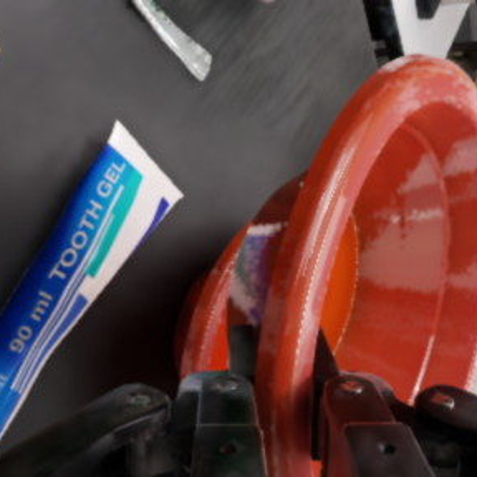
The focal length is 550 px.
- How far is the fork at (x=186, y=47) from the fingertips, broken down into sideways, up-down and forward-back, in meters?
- 0.038 m to the left; 0.107 m up; 0.173 m forward
